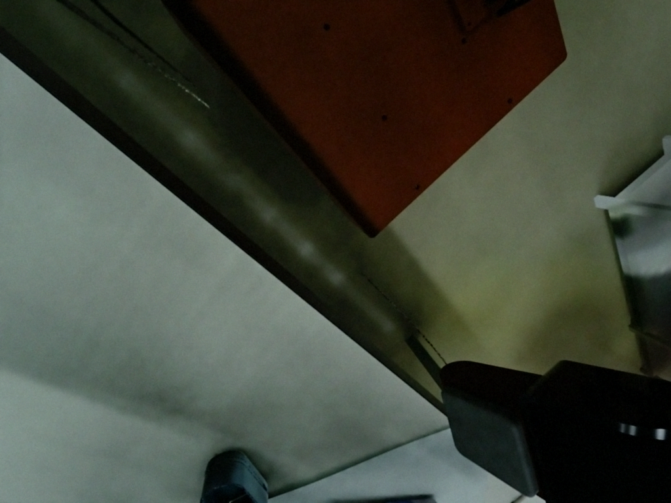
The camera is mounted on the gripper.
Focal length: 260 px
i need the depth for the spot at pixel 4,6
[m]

0.568 m

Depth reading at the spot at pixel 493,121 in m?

0.618 m

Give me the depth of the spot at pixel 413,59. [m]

0.523 m

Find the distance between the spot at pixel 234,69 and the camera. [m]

0.454 m

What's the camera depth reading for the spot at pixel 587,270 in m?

1.432 m

